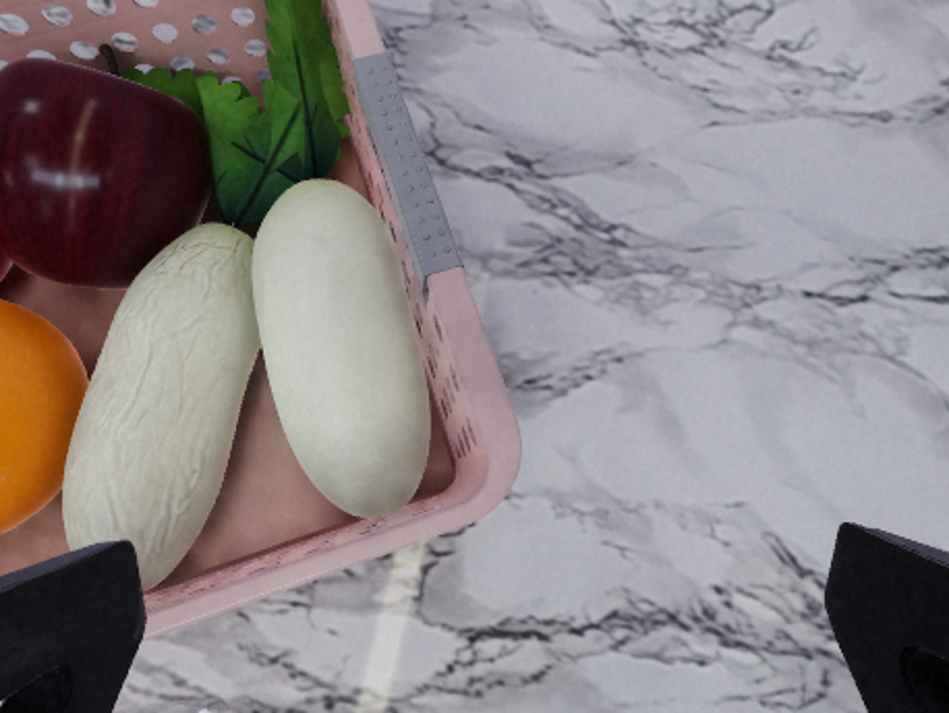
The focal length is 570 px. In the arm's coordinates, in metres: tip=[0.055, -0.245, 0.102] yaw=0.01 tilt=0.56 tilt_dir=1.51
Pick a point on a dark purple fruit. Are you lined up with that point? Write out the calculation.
Dark purple fruit: at (85, 135)
Spot straight below the gripper: (452, 517)
Error right in the picture ≈ -0.120 m
Error up in the picture ≈ 0.120 m
Picture right, in the arm's axes = (cos(yaw), sin(yaw)) = (cos(0.01), sin(0.01)) = (1.000, 0.010)
Picture up, in the arm's axes = (-sin(yaw), cos(yaw)) = (-0.010, 1.000)
Move = error right * picture right + error up * picture up = -0.120 * (1.000, 0.010) + 0.120 * (-0.010, 1.000) = (-0.121, 0.119) m
Goal = tip + move = (0.055, -0.245) + (-0.121, 0.119) = (-0.066, -0.126) m
Distance to move = sqrt((-0.121)^2 + 0.119^2) = 0.170 m
Lined up (within 0.02 m)? 0.170 >= 0.02, so no
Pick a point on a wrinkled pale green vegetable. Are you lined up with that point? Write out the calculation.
Wrinkled pale green vegetable: at (114, 483)
Spot straight below the gripper: (452, 517)
Error right in the picture ≈ -0.106 m
Error up in the picture ≈ 0.012 m
Picture right, in the arm's axes = (cos(yaw), sin(yaw)) = (cos(0.01), sin(0.01)) = (1.000, 0.010)
Picture up, in the arm's axes = (-sin(yaw), cos(yaw)) = (-0.010, 1.000)
Move = error right * picture right + error up * picture up = -0.106 * (1.000, 0.010) + 0.012 * (-0.010, 1.000) = (-0.106, 0.011) m
Goal = tip + move = (0.055, -0.245) + (-0.106, 0.011) = (-0.051, -0.234) m
Distance to move = sqrt((-0.106)^2 + 0.011^2) = 0.107 m
Lined up (within 0.02 m)? 0.107 >= 0.02, so no
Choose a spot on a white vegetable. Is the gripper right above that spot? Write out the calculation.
White vegetable: at (328, 320)
Spot straight below the gripper: (452, 517)
Error right in the picture ≈ -0.042 m
Error up in the picture ≈ 0.064 m
Picture right, in the arm's axes = (cos(yaw), sin(yaw)) = (cos(0.01), sin(0.01)) = (1.000, 0.010)
Picture up, in the arm's axes = (-sin(yaw), cos(yaw)) = (-0.010, 1.000)
Move = error right * picture right + error up * picture up = -0.042 * (1.000, 0.010) + 0.064 * (-0.010, 1.000) = (-0.043, 0.064) m
Goal = tip + move = (0.055, -0.245) + (-0.043, 0.064) = (0.012, -0.181) m
Distance to move = sqrt((-0.043)^2 + 0.064^2) = 0.077 m
Lined up (within 0.02 m)? 0.077 >= 0.02, so no
